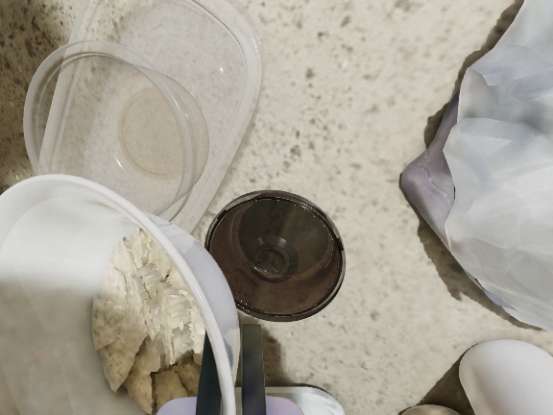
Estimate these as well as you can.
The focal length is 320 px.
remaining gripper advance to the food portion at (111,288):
2.2 in
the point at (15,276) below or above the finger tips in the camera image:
above
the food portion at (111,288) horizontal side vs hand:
left
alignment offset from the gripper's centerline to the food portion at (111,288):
2.8 in to the left and 1.0 in down
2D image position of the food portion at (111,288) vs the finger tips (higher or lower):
higher
